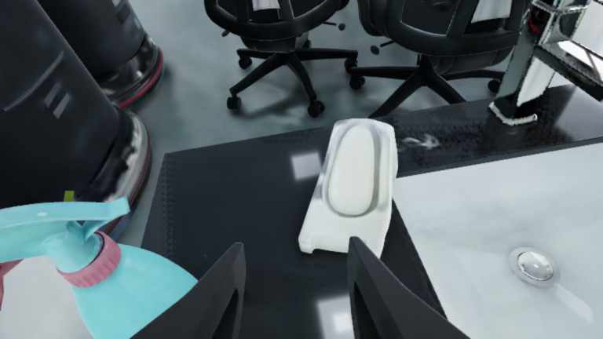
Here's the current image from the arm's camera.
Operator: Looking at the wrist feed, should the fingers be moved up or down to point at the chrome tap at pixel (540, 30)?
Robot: up
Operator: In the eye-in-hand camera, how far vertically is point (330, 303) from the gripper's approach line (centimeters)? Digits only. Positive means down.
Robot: +17.5
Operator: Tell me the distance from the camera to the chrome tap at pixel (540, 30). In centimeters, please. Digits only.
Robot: 35.4
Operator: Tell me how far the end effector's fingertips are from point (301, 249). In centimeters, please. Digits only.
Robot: 22.5
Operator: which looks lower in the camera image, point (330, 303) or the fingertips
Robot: point (330, 303)
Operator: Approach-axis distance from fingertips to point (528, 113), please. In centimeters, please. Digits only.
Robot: 32.1
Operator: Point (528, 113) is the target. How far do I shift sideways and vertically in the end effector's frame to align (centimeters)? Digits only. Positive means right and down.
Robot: +30.5, +7.1
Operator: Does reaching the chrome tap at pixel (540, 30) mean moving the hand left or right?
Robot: right
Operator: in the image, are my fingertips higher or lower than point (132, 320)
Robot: higher
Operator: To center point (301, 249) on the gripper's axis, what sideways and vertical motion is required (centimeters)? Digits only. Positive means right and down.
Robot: +0.2, +15.8
